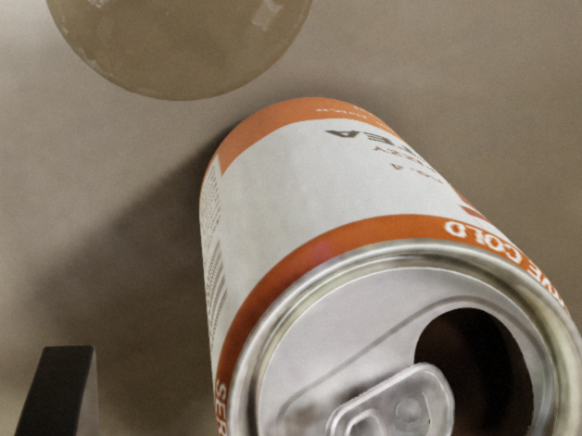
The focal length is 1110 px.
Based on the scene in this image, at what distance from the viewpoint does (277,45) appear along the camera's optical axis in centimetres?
28.0

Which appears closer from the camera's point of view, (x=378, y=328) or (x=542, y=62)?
(x=378, y=328)

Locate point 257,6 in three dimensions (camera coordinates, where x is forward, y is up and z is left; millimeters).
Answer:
(277, 53, 8)

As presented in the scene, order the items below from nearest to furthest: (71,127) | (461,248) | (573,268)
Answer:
(461,248) < (71,127) < (573,268)

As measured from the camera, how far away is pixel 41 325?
29.3 centimetres

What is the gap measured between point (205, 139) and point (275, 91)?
2.2cm

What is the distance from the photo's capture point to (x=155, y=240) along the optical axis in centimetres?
29.1

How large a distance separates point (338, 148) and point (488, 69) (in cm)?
8.8

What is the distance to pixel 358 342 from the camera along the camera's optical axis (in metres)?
0.163

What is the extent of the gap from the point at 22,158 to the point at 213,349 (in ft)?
0.400

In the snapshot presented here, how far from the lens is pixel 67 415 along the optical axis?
0.427ft

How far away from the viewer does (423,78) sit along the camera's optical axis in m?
0.287

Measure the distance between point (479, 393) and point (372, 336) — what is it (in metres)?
0.025

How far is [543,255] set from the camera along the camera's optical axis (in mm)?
303

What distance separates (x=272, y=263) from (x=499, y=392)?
42 mm

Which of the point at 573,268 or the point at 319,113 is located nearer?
the point at 319,113

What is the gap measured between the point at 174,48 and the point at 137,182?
1.42 inches

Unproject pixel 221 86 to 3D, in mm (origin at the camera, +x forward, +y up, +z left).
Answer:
(282, 33, 17)

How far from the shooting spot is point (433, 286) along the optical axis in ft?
0.530

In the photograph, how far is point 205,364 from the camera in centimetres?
30.1

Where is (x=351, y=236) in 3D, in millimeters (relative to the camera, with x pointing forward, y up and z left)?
(162, -3, -9)

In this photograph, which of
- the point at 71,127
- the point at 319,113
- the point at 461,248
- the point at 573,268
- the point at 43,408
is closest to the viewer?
the point at 43,408

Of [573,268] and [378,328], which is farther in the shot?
[573,268]
